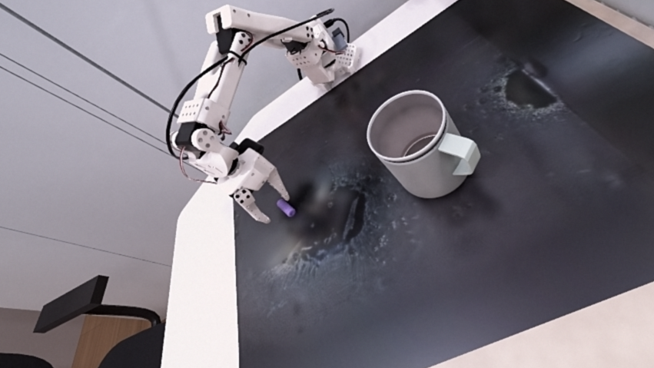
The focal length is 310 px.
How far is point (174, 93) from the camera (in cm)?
68.4
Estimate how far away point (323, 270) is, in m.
0.402
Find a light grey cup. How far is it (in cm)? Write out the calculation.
Location: (412, 117)
Endpoints: (386, 101), (457, 187)
Apparent size = sqrt((457 - 386)^2 + (187 - 101)^2) = 112 px
Real size ≈ 12.8 cm
Distance = focal length * real size / apparent size = 310 * 12.8 / 112 = 35.4 cm
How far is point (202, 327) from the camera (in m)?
0.463
